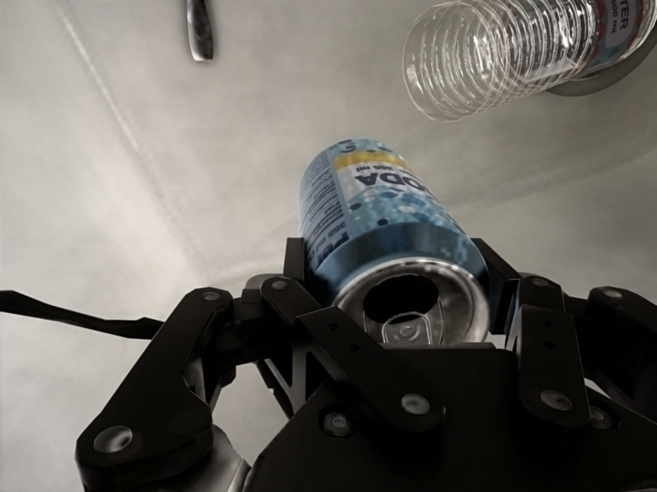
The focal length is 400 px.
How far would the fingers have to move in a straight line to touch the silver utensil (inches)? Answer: 8.2 in
